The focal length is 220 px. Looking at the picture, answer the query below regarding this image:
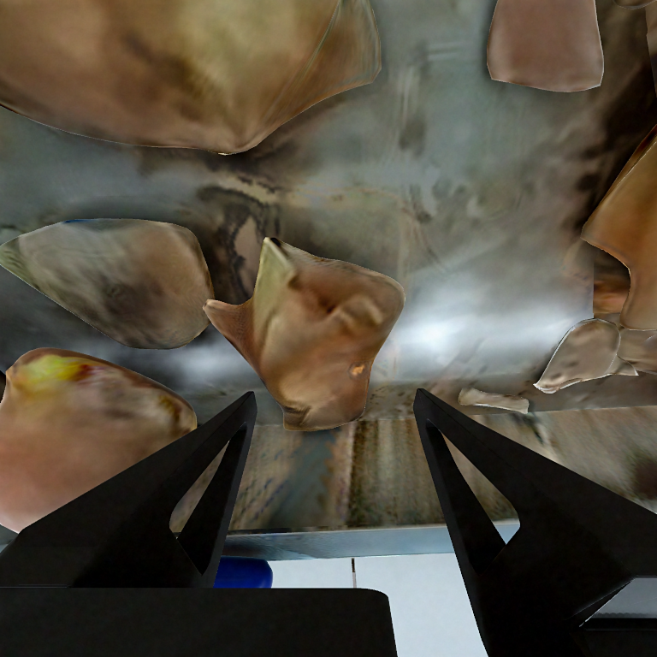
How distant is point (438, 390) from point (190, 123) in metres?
0.18

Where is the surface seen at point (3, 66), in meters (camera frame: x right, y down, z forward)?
(-0.092, -0.075, 0.064)

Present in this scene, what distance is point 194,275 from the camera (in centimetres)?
9.9

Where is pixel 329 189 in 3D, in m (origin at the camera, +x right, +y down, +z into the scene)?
(0.001, -0.058, 0.094)

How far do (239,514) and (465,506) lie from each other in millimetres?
111

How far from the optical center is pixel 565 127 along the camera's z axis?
0.278 feet

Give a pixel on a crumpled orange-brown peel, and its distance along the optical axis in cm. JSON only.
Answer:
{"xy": [302, 333], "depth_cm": 9.0}

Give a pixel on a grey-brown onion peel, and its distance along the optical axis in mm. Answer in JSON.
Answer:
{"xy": [165, 274], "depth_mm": 99}

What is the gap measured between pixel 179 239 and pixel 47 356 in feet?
0.25

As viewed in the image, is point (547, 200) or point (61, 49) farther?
point (547, 200)

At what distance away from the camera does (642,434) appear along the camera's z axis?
0.14 m

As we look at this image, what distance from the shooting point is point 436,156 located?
8.9 cm

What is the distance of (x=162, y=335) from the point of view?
4.50 inches

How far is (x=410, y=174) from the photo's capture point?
0.301 ft

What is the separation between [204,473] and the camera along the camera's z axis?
0.460 feet

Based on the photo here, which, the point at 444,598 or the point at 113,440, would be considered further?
the point at 444,598

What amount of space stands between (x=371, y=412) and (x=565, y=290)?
130mm

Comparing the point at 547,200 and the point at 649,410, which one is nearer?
the point at 547,200

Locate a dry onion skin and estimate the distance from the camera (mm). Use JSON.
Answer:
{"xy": [574, 357], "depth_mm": 133}

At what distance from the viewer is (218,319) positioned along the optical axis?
3.69 inches
